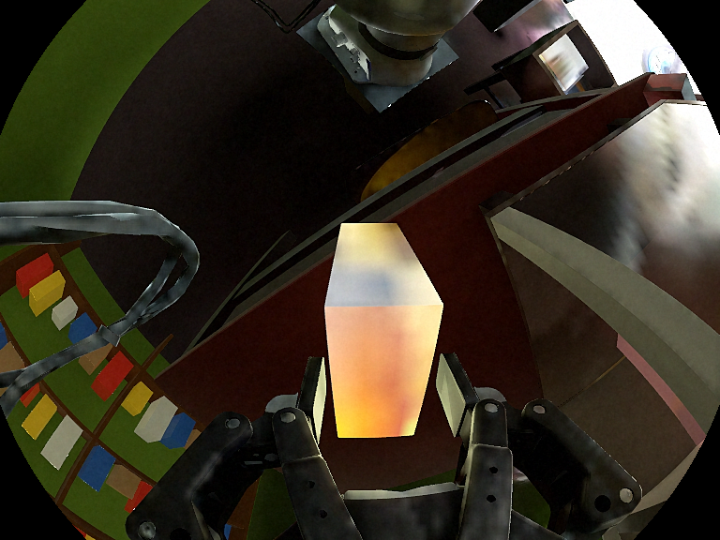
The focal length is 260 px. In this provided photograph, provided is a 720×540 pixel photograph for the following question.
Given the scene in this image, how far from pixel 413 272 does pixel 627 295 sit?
8.9 centimetres

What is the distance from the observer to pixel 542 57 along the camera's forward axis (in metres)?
0.375

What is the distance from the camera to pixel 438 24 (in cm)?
10.3

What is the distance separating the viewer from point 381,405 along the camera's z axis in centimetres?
11.4

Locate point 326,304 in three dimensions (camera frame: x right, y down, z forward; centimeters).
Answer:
(-1.2, 1.2, 9.2)

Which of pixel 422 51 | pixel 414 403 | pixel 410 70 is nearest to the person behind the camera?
pixel 414 403

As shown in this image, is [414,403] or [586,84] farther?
[586,84]

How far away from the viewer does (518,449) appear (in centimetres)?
6.9

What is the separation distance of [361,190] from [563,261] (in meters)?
0.499

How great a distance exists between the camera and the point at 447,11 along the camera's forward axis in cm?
8.9

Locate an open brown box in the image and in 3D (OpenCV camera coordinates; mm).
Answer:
[533, 73], at (389, -439, 384)

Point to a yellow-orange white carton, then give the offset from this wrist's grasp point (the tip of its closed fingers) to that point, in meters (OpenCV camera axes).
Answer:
(372, 353), offset (-0.006, -0.016, -0.026)

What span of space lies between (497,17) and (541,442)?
1.128 meters

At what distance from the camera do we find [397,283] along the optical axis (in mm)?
107

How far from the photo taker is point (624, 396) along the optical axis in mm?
188

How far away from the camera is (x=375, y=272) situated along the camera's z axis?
117 mm

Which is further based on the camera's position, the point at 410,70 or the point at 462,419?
the point at 410,70

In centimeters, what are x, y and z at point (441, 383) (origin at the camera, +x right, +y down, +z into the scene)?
(3.9, 5.5, 11.6)

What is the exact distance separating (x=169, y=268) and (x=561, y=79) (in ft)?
2.591
